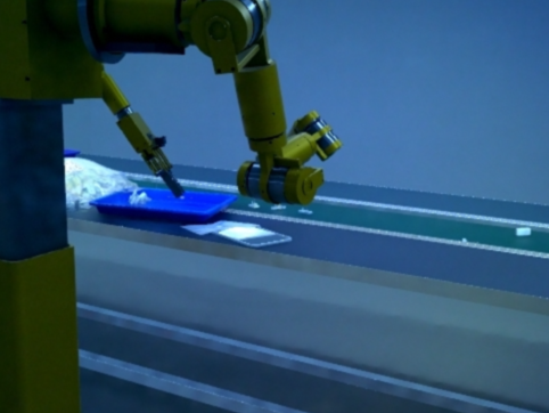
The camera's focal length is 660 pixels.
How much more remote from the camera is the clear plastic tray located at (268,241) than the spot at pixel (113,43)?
about 16.3 inches

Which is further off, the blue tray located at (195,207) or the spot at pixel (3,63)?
the blue tray located at (195,207)

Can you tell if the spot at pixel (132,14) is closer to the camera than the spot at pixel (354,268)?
yes

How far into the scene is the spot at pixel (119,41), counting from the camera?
about 44.3 inches

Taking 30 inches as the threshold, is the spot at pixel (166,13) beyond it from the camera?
yes

